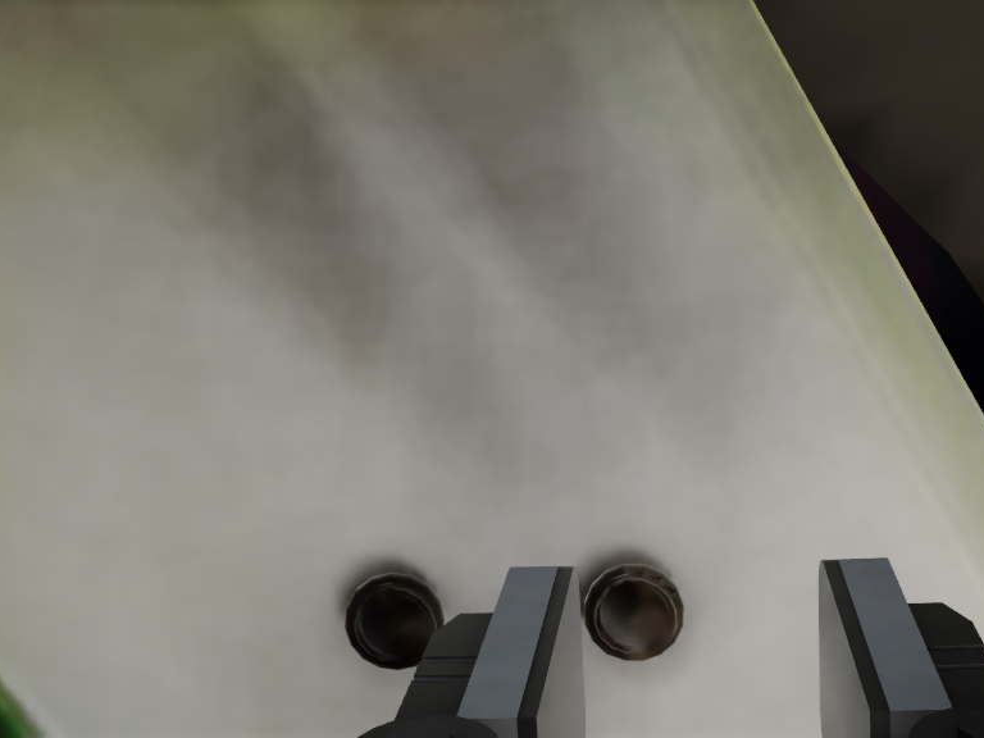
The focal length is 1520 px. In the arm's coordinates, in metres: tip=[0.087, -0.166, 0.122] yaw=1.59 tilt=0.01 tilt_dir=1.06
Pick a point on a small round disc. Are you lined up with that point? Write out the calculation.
Small round disc: pixel (636, 611)
Where the gripper would land: (693, 494)
Offset right in the image ≈ -0.008 m
Offset up in the image ≈ -0.016 m
Image right, in the arm's axes = (cos(yaw), sin(yaw)) = (cos(1.59), sin(1.59)) = (-0.019, 1.000)
Image up, in the arm's axes = (-sin(yaw), cos(yaw)) = (-1.000, -0.019)
Move = offset right × image right + offset up × image up = -0.008 × (-0.019, 1.000) + (-0.016) × (-1.000, -0.019) = (0.016, -0.008) m
New position = tip + move = (0.087, -0.166) + (0.016, -0.008) = (0.103, -0.174) m
Length of the move = √(0.016² + (-0.008)²) = 0.018 m
Lined up (within 0.02 m)? 0.018 < 0.02, so yes
